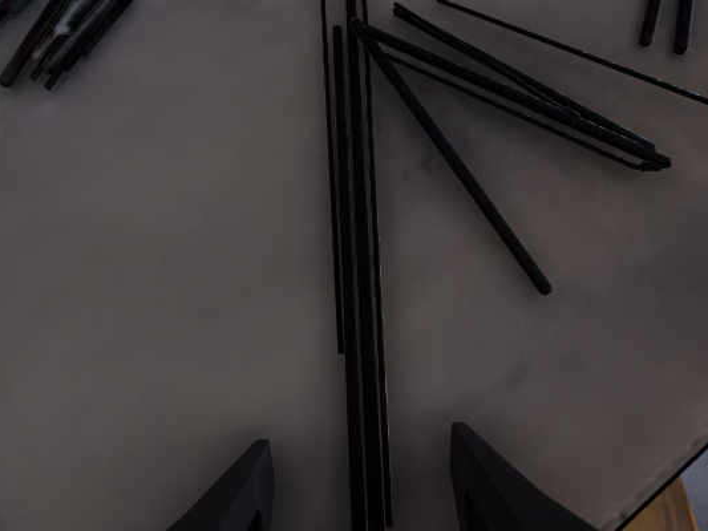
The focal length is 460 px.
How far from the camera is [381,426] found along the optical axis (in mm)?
112

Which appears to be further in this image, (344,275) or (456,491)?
(344,275)

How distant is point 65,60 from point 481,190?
14.1 centimetres

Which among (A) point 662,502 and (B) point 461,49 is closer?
(B) point 461,49

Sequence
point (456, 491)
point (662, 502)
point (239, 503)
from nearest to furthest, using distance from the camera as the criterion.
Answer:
point (239, 503) → point (456, 491) → point (662, 502)

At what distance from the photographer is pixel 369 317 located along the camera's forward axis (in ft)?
0.40

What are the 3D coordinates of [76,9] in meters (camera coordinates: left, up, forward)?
(0.096, 0.089, 0.161)

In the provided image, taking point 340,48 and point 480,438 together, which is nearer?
point 480,438

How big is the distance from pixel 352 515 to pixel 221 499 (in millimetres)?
38

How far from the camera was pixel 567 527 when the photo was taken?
64 millimetres

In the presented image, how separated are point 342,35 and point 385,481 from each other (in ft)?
0.45

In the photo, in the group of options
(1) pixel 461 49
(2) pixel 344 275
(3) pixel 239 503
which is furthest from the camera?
(1) pixel 461 49

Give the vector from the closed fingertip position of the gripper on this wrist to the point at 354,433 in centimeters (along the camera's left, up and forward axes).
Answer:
(0.2, 0.4, 0.1)

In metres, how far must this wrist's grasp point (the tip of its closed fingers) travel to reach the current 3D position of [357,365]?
0.02

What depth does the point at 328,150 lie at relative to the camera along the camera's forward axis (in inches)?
5.57

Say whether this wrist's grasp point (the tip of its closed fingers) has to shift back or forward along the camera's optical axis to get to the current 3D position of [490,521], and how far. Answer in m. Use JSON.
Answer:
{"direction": "back", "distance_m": 0.032}

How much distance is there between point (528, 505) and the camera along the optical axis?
0.07 meters

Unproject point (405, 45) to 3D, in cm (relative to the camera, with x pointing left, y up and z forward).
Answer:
(-1.6, 6.7, 14.2)

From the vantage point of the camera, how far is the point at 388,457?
0.360ft

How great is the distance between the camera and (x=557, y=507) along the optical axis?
6.9 centimetres

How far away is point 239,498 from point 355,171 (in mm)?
90

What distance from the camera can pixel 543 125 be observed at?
0.13 meters

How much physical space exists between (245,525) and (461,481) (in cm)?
4.5

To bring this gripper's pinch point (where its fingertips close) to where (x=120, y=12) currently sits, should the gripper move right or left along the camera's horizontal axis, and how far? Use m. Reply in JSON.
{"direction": "left", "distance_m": 0.084}

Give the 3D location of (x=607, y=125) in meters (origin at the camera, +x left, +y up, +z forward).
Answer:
(-0.071, 0.039, 0.129)

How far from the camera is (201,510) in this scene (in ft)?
0.26

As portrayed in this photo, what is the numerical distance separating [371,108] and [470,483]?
108 millimetres
